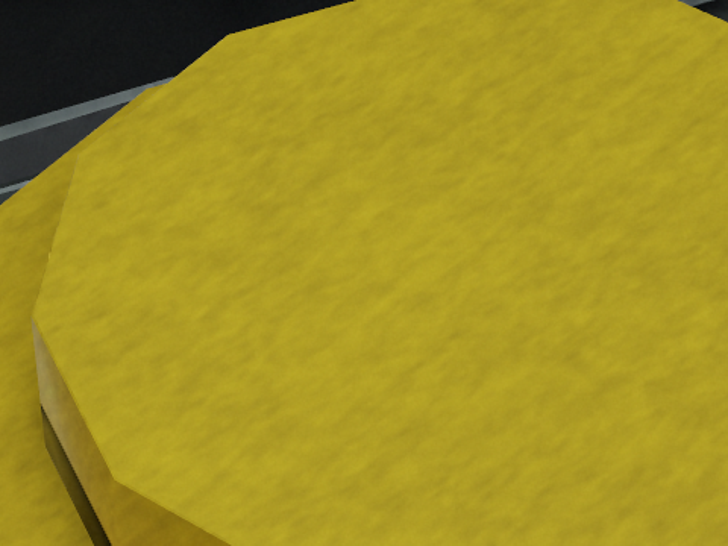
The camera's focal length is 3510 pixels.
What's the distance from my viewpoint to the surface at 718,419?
52.2 cm
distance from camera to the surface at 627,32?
59.0 cm
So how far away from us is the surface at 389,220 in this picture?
55.6 cm
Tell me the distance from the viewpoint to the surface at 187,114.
57.6 cm
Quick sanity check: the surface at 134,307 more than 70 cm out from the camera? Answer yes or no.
no
